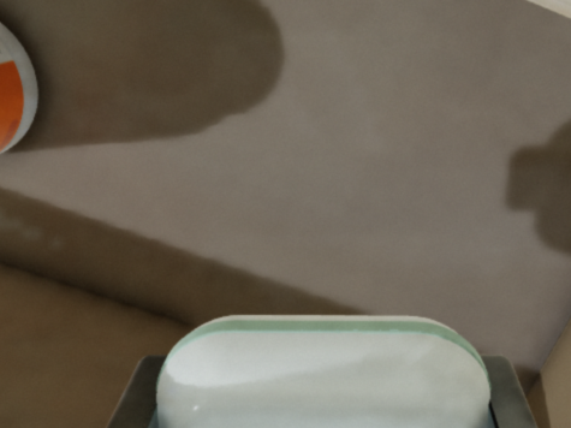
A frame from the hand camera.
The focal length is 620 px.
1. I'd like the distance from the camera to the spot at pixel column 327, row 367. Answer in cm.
9.1
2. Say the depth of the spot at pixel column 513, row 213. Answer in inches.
8.3
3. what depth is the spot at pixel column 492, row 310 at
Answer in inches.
8.8
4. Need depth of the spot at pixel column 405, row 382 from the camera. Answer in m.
0.089
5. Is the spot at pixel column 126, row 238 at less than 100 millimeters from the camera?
Nope
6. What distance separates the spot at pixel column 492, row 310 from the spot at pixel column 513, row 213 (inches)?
1.5
